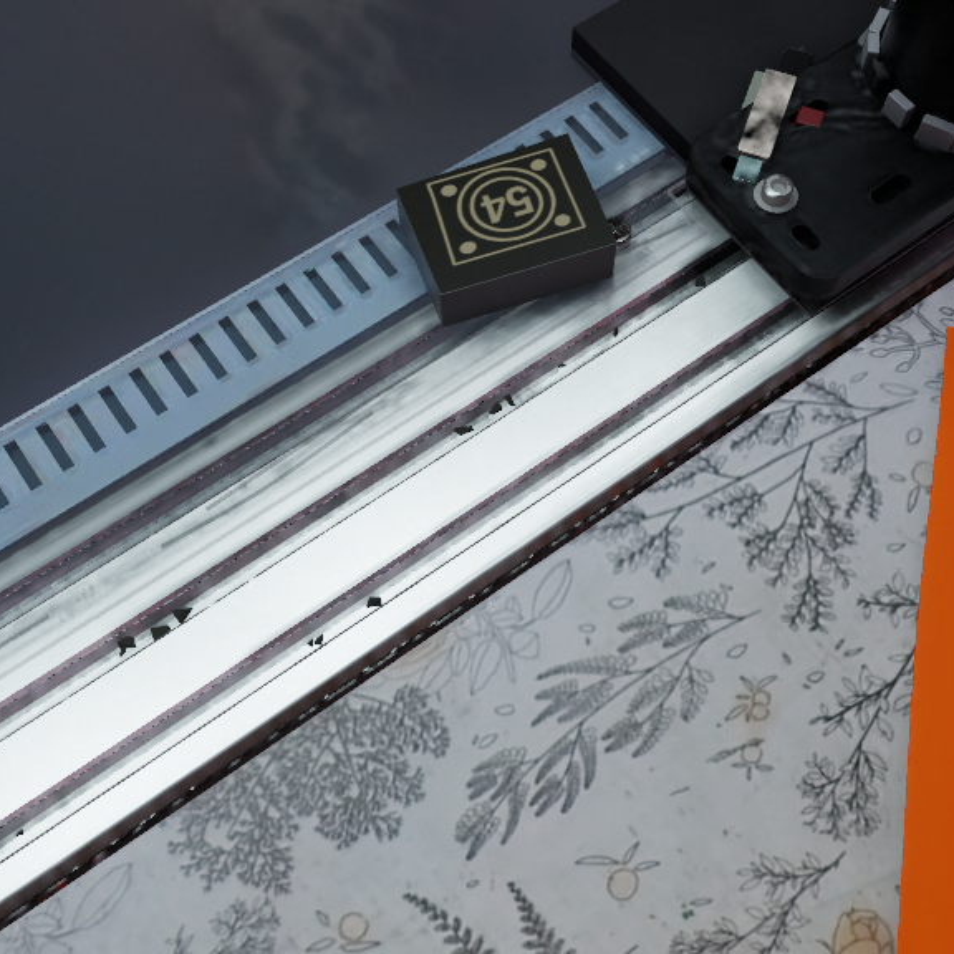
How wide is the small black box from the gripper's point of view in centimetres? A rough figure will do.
6 centimeters.
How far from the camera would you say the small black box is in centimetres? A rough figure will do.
40 centimeters.
